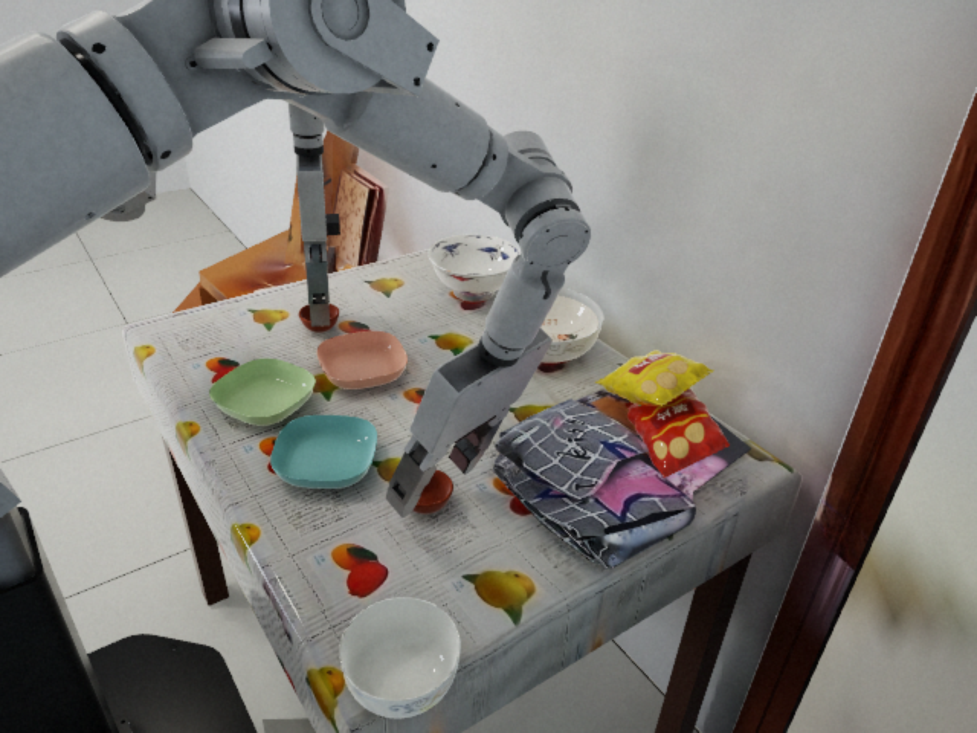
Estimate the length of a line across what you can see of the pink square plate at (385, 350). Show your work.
Physical size ≈ 14.4 cm
Edges: (322, 366), (406, 352)
Apparent size = √((406 - 322)² + (366 - 352)²) = 85 px
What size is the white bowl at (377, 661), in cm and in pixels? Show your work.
Physical size ≈ 12.5 cm
Edges: (338, 657), (459, 657)
Apparent size = 459 - 338 = 121 px
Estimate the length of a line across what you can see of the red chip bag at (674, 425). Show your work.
Physical size ≈ 10.8 cm
Edges: (642, 441), (708, 409)
Apparent size = √((708 - 642)² + (441 - 409)²) = 73 px
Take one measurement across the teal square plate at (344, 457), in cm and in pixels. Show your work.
Physical size ≈ 14.5 cm
Edges: (271, 452), (374, 452)
Apparent size = 374 - 271 = 103 px
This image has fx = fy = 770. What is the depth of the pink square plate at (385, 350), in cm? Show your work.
Depth = focal length · physical size / apparent size = 770 · 14.4 / 85 = 130.4 cm
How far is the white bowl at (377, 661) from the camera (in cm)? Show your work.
Depth = focal length · physical size / apparent size = 770 · 12.5 / 121 = 79.5 cm
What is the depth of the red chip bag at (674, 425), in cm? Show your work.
Depth = focal length · physical size / apparent size = 770 · 10.8 / 73 = 113.9 cm
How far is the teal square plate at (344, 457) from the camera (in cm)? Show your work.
Depth = focal length · physical size / apparent size = 770 · 14.5 / 103 = 108.4 cm
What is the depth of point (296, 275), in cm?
200.5
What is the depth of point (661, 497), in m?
1.039
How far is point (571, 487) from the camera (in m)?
1.051
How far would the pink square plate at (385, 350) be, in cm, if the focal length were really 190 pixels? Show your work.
Depth = focal length · physical size / apparent size = 190 · 14.4 / 85 = 32.2 cm
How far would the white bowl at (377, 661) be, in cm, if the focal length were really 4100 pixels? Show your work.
Depth = focal length · physical size / apparent size = 4100 · 12.5 / 121 = 423.6 cm
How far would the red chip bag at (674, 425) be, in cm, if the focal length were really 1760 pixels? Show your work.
Depth = focal length · physical size / apparent size = 1760 · 10.8 / 73 = 260.4 cm
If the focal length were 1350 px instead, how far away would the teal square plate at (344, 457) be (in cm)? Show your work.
Depth = focal length · physical size / apparent size = 1350 · 14.5 / 103 = 190.0 cm
